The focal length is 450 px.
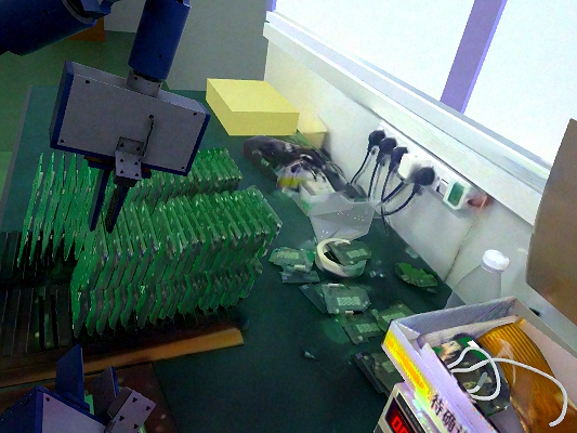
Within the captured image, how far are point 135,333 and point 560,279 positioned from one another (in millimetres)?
568

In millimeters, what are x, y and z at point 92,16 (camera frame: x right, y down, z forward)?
(-193, -196, 435)

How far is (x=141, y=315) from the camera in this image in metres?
0.61

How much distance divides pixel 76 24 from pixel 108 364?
42.0 centimetres

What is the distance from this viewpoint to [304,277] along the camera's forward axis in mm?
811

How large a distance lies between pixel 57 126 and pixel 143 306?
10.70 inches

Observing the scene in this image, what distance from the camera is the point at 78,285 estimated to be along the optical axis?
61.1cm

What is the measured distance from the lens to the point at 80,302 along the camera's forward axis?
581mm

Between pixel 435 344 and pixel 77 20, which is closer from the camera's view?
pixel 77 20

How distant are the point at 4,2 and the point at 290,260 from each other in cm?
58.2

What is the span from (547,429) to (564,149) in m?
0.33

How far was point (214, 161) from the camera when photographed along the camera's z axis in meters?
0.77

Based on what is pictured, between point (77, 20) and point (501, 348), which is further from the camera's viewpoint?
point (501, 348)

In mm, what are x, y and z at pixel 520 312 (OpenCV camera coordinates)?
(281, 116, 552)

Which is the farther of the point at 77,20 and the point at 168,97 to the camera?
the point at 168,97

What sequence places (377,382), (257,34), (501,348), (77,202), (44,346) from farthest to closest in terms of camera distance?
1. (257,34)
2. (77,202)
3. (377,382)
4. (44,346)
5. (501,348)

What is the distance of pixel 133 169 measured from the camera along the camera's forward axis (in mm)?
487

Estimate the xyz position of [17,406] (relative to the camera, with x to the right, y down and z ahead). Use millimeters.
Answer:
(-192, 135, 312)

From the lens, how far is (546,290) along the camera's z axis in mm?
605

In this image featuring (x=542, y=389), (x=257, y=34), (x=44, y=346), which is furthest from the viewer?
(x=257, y=34)

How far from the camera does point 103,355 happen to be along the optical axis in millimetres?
603

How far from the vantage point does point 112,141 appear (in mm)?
481

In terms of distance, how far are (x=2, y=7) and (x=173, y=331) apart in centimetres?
43.8
